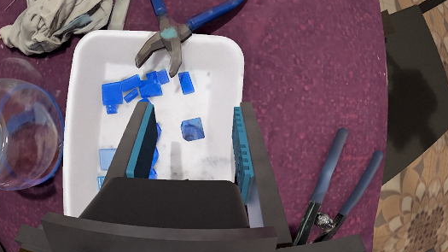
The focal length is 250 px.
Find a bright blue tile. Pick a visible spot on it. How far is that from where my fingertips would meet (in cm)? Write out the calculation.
Where the fingertips would meet: pixel (194, 120), depth ≈ 13.1 cm
Bright blue tile: pixel (113, 96), depth ≈ 22.2 cm
Forward = object depth − fingertip depth = 22.2 − 13.1 = 9.1 cm
Right of the fingertips ≈ -8.0 cm
Down from the fingertips ≈ -1.0 cm
Straight-line distance = √(forward² + right² + down²) = √(9.1² + (-8.0)² + (-1.0)²) = 12.2 cm
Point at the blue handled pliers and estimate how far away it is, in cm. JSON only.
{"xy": [167, 33], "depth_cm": 20.4}
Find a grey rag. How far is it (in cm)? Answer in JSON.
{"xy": [52, 14], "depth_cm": 20.5}
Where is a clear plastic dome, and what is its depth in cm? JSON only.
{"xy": [27, 118], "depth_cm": 17.3}
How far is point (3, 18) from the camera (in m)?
0.242
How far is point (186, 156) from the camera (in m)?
0.219
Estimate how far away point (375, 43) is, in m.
0.235
